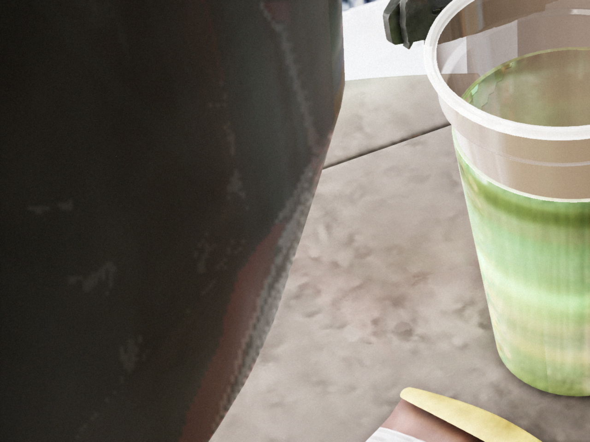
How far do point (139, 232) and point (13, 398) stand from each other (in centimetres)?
2.6

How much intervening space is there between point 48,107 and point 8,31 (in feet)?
0.048

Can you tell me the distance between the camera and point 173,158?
258mm

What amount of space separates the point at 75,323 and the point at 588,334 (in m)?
0.324

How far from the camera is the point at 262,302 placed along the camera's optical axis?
0.992ft

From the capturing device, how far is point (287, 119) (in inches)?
10.86

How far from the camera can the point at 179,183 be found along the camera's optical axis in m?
0.262

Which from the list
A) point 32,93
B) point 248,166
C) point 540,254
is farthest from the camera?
point 540,254

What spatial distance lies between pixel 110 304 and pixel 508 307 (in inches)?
12.49

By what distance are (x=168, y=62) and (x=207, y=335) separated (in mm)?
56

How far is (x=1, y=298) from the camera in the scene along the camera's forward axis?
0.244m

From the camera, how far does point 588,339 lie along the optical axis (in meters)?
0.564

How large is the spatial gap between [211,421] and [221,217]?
4.5 cm

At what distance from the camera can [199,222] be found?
0.270 meters

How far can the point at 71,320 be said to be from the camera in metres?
0.257

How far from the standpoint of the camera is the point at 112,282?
10.28 inches

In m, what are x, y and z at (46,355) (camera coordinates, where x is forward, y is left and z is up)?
(0.257, 0.031, -0.017)

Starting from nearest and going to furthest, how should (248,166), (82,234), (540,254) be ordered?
(82,234), (248,166), (540,254)

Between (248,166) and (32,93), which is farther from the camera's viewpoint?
(248,166)

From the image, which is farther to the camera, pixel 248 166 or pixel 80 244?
pixel 248 166

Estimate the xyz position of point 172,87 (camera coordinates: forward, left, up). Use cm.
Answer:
(24.8, 1.5, 1.6)

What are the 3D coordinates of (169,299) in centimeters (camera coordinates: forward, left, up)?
(27.4, 1.7, -1.1)

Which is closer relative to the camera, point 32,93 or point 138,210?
point 32,93
